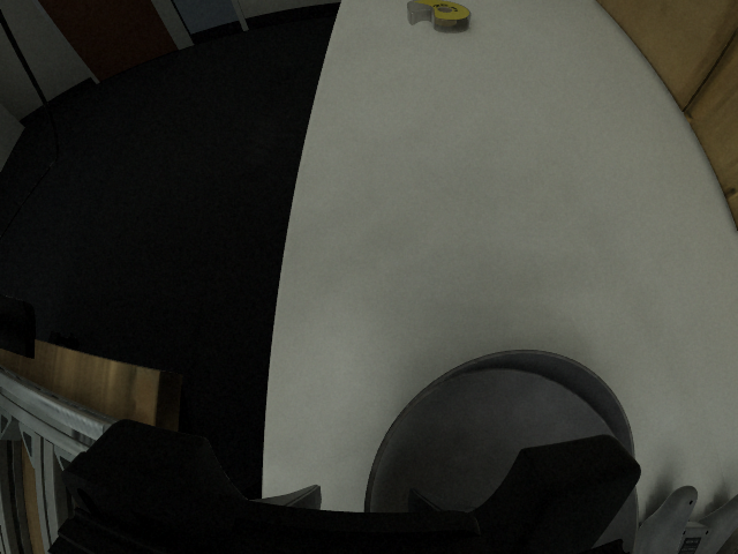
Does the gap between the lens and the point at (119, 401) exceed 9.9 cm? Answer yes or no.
yes
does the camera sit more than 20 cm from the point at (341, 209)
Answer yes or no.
yes
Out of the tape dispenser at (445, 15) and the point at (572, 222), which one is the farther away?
the tape dispenser at (445, 15)
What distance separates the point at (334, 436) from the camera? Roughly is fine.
23 cm
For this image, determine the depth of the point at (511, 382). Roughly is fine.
20 cm
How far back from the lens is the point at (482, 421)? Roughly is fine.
21 cm
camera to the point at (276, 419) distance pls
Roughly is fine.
24 cm
